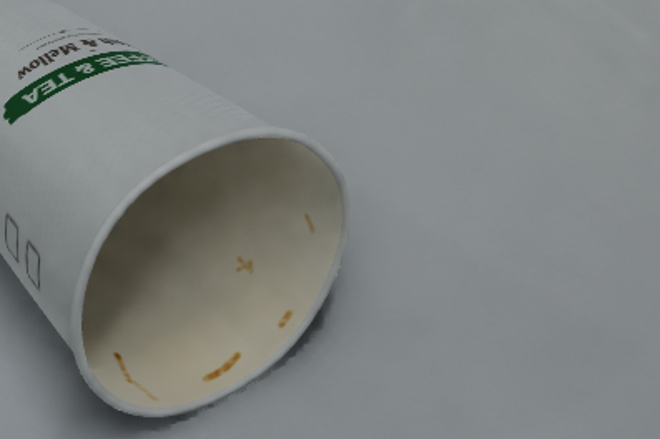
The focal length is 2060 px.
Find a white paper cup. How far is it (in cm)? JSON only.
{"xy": [35, 137], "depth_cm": 54.3}
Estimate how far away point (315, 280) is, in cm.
56.4
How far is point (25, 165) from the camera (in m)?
0.54
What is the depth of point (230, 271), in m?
0.58
